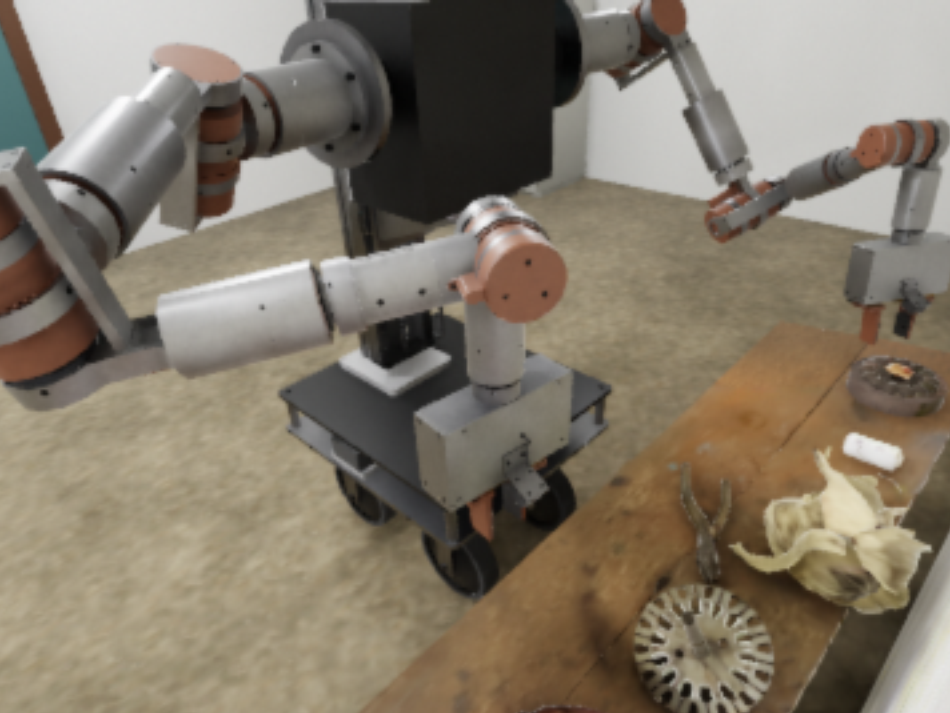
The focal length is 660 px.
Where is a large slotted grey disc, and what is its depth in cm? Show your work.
Position in the image: (697, 660)
Edge pixels: (657, 699), (750, 606)
Apparent size = √((750 − 657)² + (699 − 606)²) = 132 px
True size ≈ 14.0 cm
Depth = focal length × true size ÷ apparent size = 660 × 14.0 ÷ 132 = 70.0 cm
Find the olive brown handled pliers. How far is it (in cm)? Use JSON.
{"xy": [708, 535], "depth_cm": 85.7}
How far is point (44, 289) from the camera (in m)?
0.38
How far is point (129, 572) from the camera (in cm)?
148.1
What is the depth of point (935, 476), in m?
1.61
